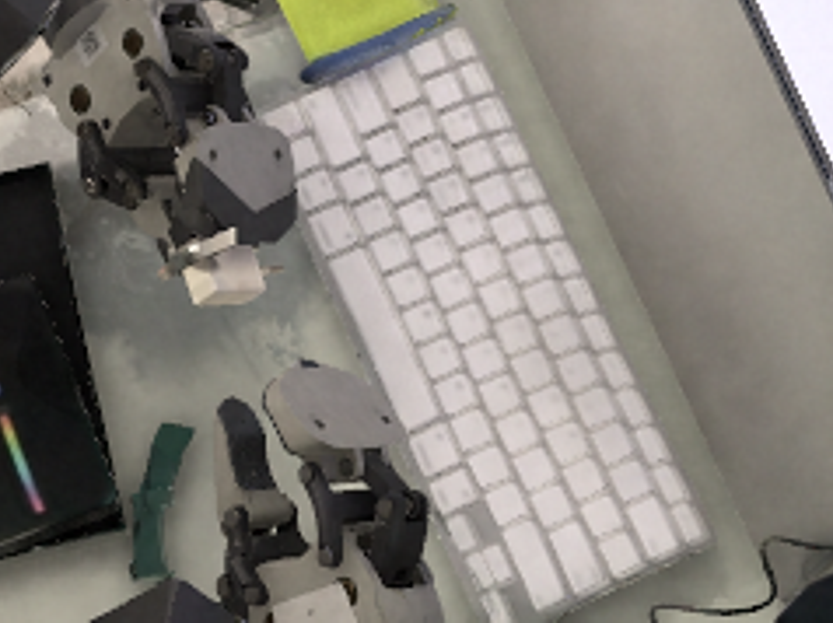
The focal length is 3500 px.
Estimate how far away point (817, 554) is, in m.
1.547
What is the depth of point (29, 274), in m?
1.668
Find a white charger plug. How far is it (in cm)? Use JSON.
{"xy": [208, 264], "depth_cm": 142.0}
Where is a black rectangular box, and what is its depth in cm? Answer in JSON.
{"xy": [29, 463], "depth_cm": 161.1}
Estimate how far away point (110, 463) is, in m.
1.616
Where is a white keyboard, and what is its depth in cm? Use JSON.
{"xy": [400, 162], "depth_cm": 167.7}
